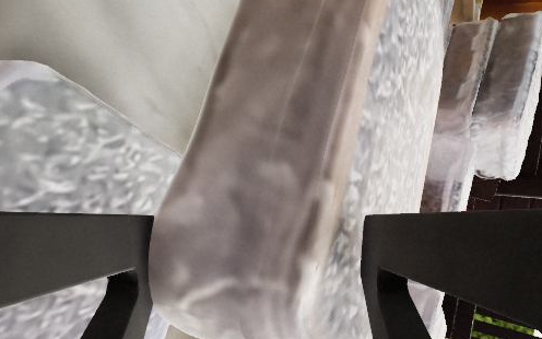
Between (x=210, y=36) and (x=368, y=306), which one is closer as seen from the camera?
(x=368, y=306)

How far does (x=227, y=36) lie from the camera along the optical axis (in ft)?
0.355

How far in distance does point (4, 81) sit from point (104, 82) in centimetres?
7.2

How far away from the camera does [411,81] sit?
0.127 metres

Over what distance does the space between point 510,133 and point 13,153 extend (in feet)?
1.226

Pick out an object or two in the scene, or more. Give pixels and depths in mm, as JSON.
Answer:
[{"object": "translucent rounded block", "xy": [502, 143], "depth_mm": 380}]

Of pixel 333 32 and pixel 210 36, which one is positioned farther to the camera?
pixel 210 36

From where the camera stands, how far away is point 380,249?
0.246ft

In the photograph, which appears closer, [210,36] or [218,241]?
[218,241]

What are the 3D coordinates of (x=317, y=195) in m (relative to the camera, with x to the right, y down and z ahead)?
(0.009, 0.005, 0.079)

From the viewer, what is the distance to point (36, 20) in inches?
5.95

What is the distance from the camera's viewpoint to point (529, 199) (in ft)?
4.092

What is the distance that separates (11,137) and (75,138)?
0.018 m

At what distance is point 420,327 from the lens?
71 millimetres

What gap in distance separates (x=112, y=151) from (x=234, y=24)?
0.186ft

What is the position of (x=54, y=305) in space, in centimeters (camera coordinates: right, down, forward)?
(-6.3, 3.9, 12.1)

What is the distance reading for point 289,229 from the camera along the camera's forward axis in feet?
0.252

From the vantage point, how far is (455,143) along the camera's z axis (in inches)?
14.43
